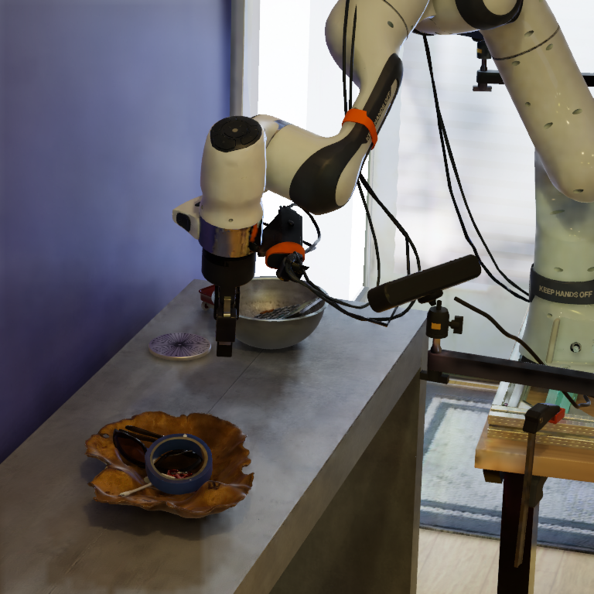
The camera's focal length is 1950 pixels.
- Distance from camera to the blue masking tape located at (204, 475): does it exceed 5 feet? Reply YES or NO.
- YES.
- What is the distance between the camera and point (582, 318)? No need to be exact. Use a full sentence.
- Seen from the camera, point (582, 318) lies at a depth of 10 feet.
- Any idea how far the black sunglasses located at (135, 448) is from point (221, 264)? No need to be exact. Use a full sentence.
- The direct distance between the black sunglasses located at (135, 448) and point (221, 264) works out to 1 foot.
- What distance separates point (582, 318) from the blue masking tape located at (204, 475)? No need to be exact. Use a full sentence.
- Going straight from point (582, 318) to the blue masking tape located at (204, 475) covers 2 feet.
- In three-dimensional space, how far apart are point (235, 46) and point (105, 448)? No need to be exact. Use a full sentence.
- The vector from point (235, 46) to point (105, 448) has a length of 4 feet.
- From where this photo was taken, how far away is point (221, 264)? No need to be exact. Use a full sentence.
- From the viewpoint of this photo, point (221, 264) is 9 feet away.
